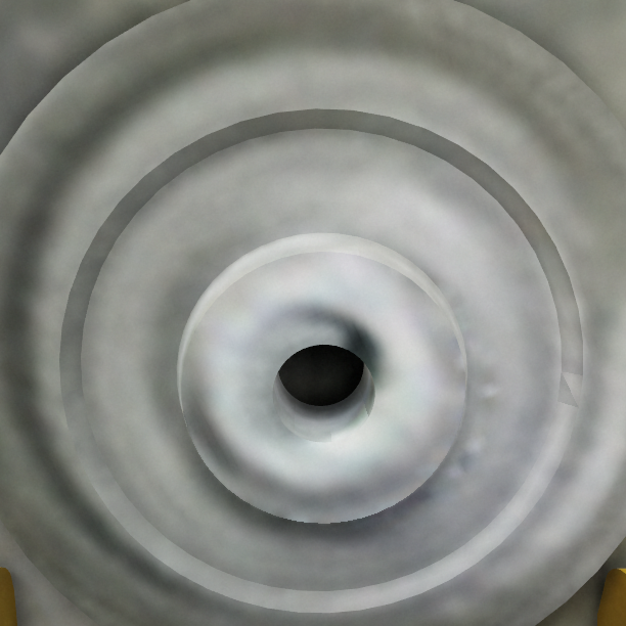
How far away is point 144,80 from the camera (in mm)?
64

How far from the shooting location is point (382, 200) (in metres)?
0.069

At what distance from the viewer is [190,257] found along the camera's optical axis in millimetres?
70

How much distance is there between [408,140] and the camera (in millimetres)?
67

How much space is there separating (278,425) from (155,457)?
0.020 meters

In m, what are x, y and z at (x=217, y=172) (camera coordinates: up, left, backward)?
(0.017, 0.012, -0.068)

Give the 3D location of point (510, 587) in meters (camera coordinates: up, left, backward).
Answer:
(-0.039, -0.028, -0.078)

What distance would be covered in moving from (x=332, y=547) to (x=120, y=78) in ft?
0.222

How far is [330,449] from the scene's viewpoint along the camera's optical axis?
6.8 cm

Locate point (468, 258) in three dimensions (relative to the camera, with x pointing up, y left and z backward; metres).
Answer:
(0.007, -0.020, -0.070)

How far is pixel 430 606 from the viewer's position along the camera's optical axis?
78 millimetres

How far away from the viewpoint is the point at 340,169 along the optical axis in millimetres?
68

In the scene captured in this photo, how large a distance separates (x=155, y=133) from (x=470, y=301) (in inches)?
1.75

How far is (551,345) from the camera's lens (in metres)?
0.073

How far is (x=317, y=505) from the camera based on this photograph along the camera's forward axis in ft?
0.229

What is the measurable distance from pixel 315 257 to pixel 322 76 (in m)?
0.021

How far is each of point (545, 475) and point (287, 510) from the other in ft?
0.117
